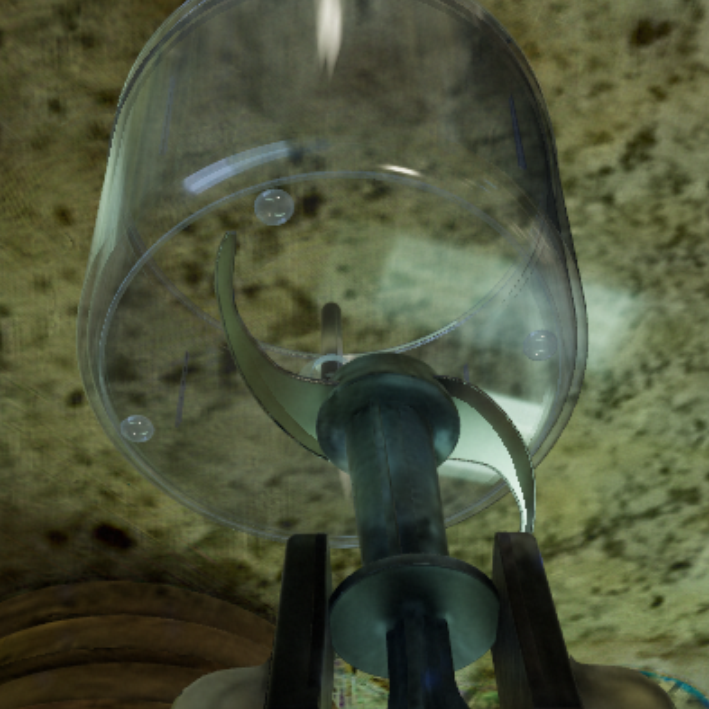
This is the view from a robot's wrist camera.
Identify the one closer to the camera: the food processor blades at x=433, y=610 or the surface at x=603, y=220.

It looks like the food processor blades at x=433, y=610 is nearer.

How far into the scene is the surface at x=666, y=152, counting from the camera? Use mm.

That's 267 millimetres.

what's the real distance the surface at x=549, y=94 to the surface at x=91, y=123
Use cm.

The distance is about 13.6 centimetres.

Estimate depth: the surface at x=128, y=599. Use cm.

Looks like 37.1 centimetres.

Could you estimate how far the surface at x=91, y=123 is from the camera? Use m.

The surface at x=91, y=123 sits about 0.261 metres away.

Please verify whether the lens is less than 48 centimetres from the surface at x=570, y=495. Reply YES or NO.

YES

